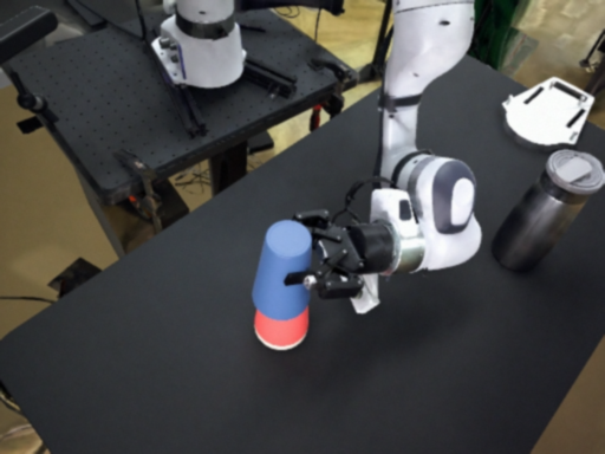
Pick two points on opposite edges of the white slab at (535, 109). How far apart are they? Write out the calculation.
Real span ≈ 18.3 cm
Endpoints: (508, 96), (580, 132)
Span in the image = √((580 - 508)² + (132 - 96)²) = 80 px
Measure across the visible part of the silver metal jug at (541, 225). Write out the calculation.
Real span ≈ 9.0 cm
Endpoints: (515, 206), (559, 239)
Span in the image = √((559 - 515)² + (239 - 206)²) = 55 px
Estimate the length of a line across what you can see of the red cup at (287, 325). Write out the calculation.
Real span ≈ 8.5 cm
Endpoints: (255, 328), (308, 324)
Span in the image = √((308 - 255)² + (328 - 324)²) = 53 px
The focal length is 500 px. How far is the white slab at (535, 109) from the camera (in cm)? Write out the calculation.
Depth = focal length · real span / span in the image = 500 · 18.3 / 80 = 114.4 cm
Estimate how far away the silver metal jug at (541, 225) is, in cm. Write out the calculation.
Depth = focal length · real span / span in the image = 500 · 9.0 / 55 = 81.8 cm
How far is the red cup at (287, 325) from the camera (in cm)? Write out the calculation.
Depth = focal length · real span / span in the image = 500 · 8.5 / 53 = 80.2 cm
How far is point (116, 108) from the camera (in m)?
1.039
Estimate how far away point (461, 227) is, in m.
0.746
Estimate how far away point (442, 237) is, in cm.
75.0
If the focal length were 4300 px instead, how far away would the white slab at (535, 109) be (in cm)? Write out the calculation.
Depth = focal length · real span / span in the image = 4300 · 18.3 / 80 = 983.6 cm
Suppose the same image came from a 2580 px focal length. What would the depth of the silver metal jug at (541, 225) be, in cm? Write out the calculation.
Depth = focal length · real span / span in the image = 2580 · 9.0 / 55 = 422.2 cm
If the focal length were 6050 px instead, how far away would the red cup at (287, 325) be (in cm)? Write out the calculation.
Depth = focal length · real span / span in the image = 6050 · 8.5 / 53 = 970.3 cm
